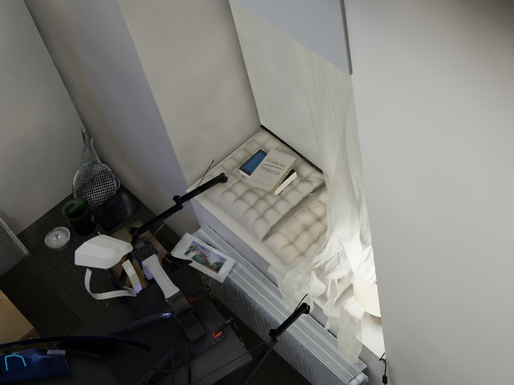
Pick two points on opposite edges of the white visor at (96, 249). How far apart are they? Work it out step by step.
Physical size ≈ 18.6 cm
Opposite edges: (79, 247), (126, 253)
Size in pixels = √((126 − 79)² + (253 − 247)²) = 47 px
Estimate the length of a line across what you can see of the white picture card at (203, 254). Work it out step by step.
Physical size ≈ 12.7 cm
Opposite edges: (196, 269), (209, 244)
Size in pixels = √((209 − 196)² + (269 − 244)²) = 28 px
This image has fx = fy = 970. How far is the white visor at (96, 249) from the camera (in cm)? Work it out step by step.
Distance from the camera = focal length × physical size ÷ size in pixels = 970 × 18.6 ÷ 47 = 383.9 cm
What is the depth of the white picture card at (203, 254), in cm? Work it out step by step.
Distance from the camera = focal length × physical size ÷ size in pixels = 970 × 12.7 ÷ 28 = 440.0 cm
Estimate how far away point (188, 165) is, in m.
4.303
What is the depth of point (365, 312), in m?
3.878
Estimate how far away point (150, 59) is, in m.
3.764
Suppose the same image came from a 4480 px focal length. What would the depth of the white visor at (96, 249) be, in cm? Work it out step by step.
Distance from the camera = focal length × physical size ÷ size in pixels = 4480 × 18.6 ÷ 47 = 1772.9 cm
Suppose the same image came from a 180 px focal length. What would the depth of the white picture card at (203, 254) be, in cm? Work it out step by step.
Distance from the camera = focal length × physical size ÷ size in pixels = 180 × 12.7 ÷ 28 = 81.6 cm
